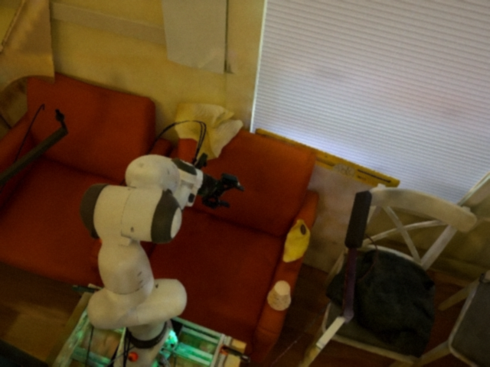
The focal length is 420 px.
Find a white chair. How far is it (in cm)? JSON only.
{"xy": [383, 199], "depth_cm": 166.5}
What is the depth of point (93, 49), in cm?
172.0
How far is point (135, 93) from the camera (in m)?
1.883
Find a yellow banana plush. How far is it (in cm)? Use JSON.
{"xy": [298, 232], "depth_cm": 174.5}
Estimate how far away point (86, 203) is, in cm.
88.3
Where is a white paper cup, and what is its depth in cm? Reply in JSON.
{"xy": [278, 293], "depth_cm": 150.5}
